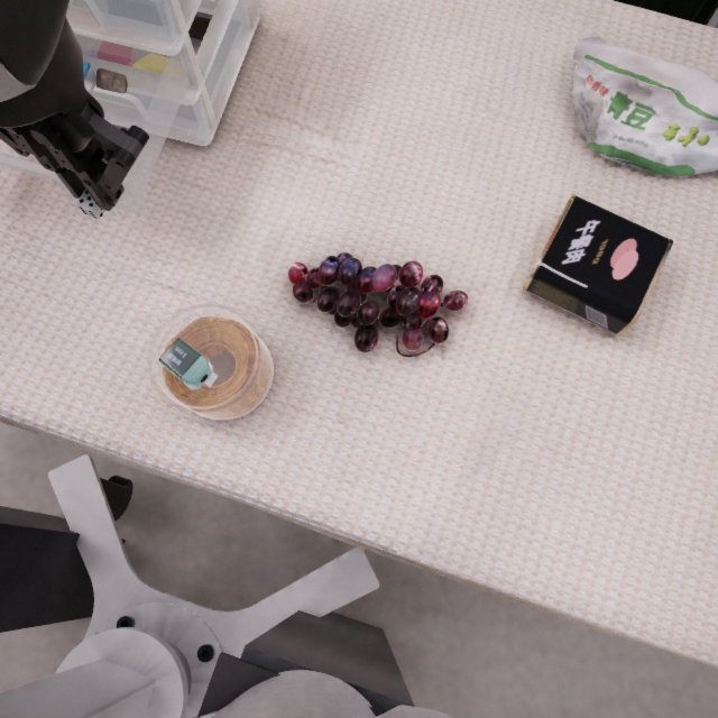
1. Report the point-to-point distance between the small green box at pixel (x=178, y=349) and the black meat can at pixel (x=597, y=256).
0.353 meters.
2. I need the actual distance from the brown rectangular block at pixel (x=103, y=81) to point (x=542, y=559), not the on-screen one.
0.554 meters.
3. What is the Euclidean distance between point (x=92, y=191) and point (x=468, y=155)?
0.363 meters.
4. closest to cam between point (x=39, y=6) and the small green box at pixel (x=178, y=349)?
Point (x=39, y=6).
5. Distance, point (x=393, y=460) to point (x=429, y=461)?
0.030 meters.
